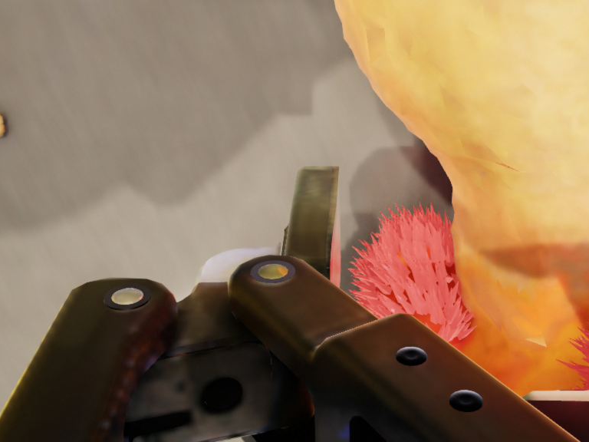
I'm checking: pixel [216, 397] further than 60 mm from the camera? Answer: yep
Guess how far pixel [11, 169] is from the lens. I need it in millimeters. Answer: around 214 mm
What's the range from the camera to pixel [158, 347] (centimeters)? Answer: around 11.0 cm
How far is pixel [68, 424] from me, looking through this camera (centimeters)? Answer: around 9.2 cm
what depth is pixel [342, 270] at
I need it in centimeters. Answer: around 21.4 cm
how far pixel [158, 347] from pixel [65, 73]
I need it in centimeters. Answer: around 11.2 cm
